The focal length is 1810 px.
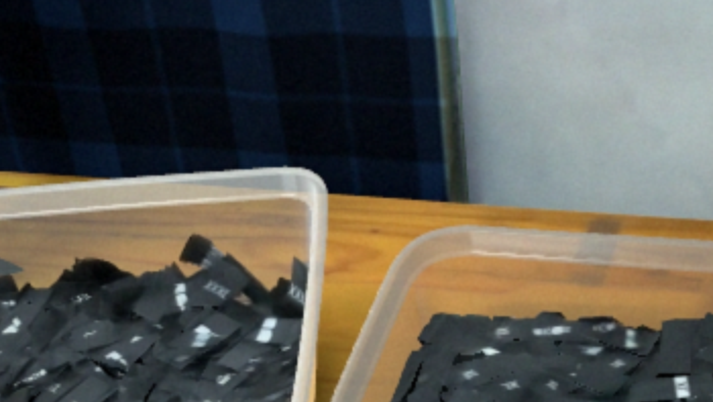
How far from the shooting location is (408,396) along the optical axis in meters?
0.614

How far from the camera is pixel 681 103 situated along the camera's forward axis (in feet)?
2.270

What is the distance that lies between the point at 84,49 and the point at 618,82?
0.736 feet

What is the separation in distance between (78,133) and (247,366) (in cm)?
19.7

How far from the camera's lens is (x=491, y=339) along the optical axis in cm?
64.8

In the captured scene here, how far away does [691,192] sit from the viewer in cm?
71.4

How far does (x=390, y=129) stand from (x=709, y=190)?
0.427 feet

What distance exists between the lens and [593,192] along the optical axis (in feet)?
2.390

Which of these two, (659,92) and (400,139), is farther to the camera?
(400,139)

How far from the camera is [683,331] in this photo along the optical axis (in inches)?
24.84

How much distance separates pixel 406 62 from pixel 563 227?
0.091 meters

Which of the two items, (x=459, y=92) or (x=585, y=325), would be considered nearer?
(x=585, y=325)

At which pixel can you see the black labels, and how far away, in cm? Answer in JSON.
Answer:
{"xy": [74, 284], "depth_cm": 66.8}

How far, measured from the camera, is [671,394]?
0.603 meters

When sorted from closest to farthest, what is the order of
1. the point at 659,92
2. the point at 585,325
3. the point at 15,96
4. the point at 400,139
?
the point at 585,325, the point at 659,92, the point at 400,139, the point at 15,96

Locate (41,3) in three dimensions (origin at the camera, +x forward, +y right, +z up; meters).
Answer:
(0.750, -0.131, 0.082)

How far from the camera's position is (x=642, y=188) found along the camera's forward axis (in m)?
0.720

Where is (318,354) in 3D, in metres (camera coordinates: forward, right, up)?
(0.680, -0.014, -0.058)
